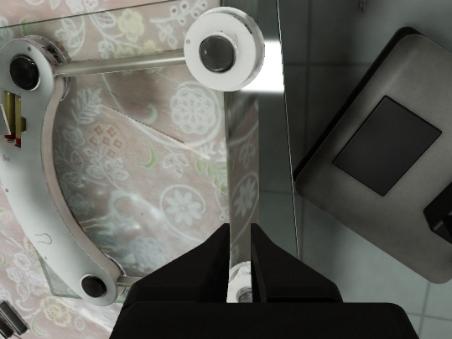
The lateral offset of the gold battery at pixel (18, 108) from the gripper fingertips is 181 mm to the left.
The lateral offset of the black battery at pixel (7, 332) from the gripper fingertips is 280 mm to the left.
The lateral offset of the spot at pixel (24, 109) from the gripper fingertips is 173 mm to the left.
The lateral offset of the spot at pixel (28, 174) from the gripper fingertips is 184 mm to the left.
The gripper-frame vertical offset from the gripper line to the black battery at pixel (7, 332) comes out to 252 mm down.
Measured from the camera, the black battery at pixel (7, 332) is 407 mm away.
Only counting the approach direction, the gold battery at pixel (18, 108) is forward of the fingertip plane by 131 mm.
